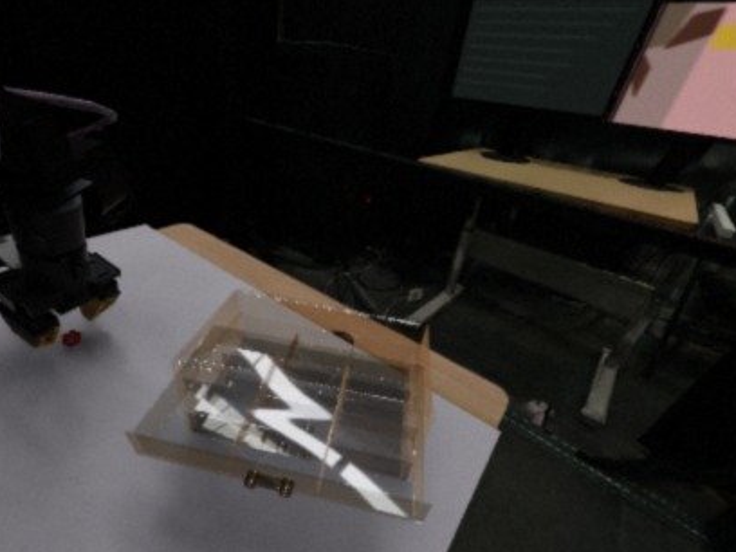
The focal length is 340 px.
The distance between the camera and the surface at (213, 184) comes out to 200.0 centimetres.
The actual distance between the clear compartment box located at (248, 397) and the surface at (608, 513) is close to 115.6 centimetres.
Measured from the camera, the clear compartment box located at (248, 397) is 29.0 centimetres away.
Of the surface at (83, 551) and the surface at (74, 27), the one in front from the camera's view is the surface at (83, 551).
